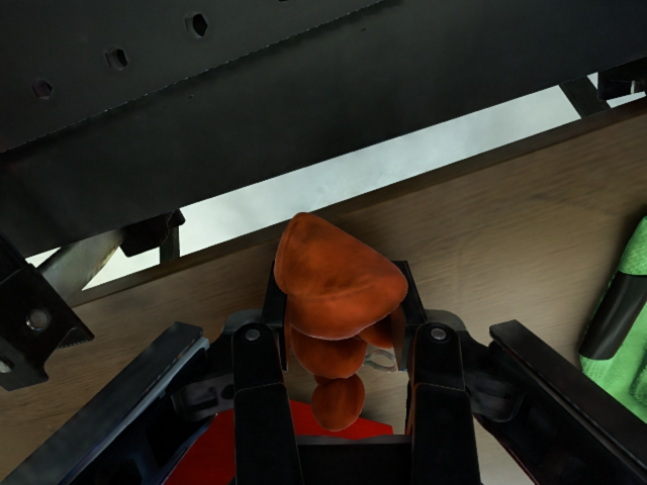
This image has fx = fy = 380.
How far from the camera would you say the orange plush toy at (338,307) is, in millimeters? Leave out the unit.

118

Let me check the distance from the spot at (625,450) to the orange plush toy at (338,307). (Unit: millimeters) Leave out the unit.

73

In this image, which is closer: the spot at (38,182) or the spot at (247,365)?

spot at (247,365)

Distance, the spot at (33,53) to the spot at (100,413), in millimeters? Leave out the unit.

99

